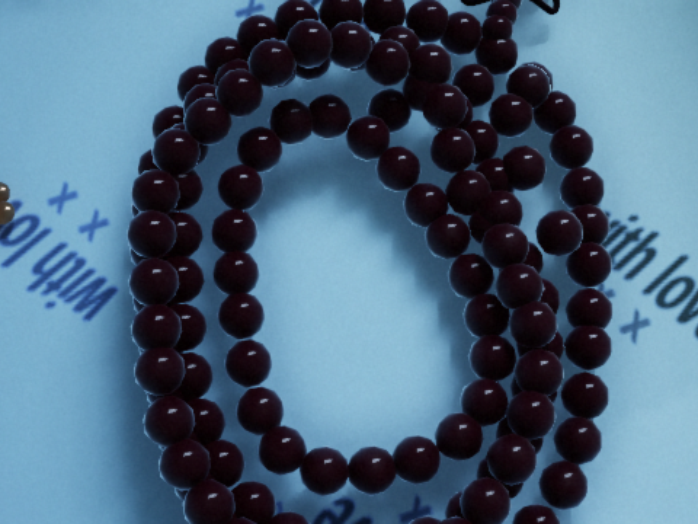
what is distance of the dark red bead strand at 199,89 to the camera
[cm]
Looks like 12 cm.

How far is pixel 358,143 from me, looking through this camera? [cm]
Roughly 13 cm.

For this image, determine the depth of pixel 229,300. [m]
Looks like 0.12 m.

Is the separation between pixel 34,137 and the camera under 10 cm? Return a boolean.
False

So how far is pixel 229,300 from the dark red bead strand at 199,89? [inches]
Around 1 in, point to point.

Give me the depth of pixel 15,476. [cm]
I'd estimate 13 cm.

